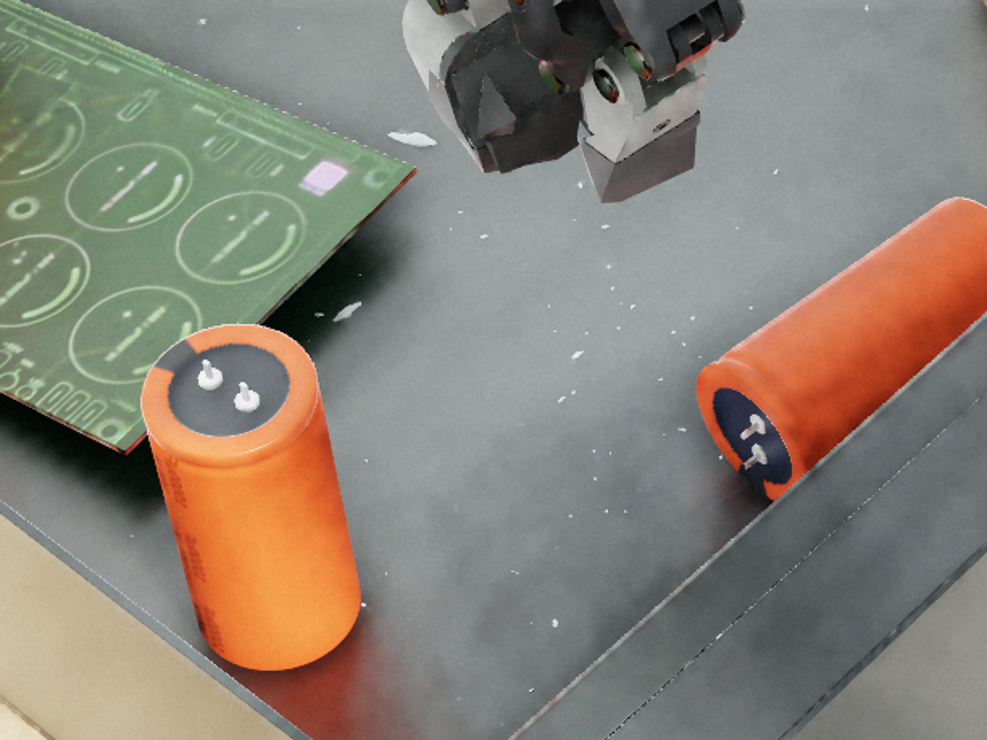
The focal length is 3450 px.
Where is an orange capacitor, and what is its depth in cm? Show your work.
Pixel: (239, 447)
Endpoints: (169, 518), (336, 477)
Span in the image = sqrt((336 - 169)^2 + (518 - 477)^2) = 172 px
True span ≈ 3.5 cm
Depth = focal length * true span / span in the image = 3450 * 3.5 / 172 = 70.2 cm
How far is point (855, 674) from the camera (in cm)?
60.4
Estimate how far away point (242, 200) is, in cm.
79.5
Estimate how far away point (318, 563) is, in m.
0.703
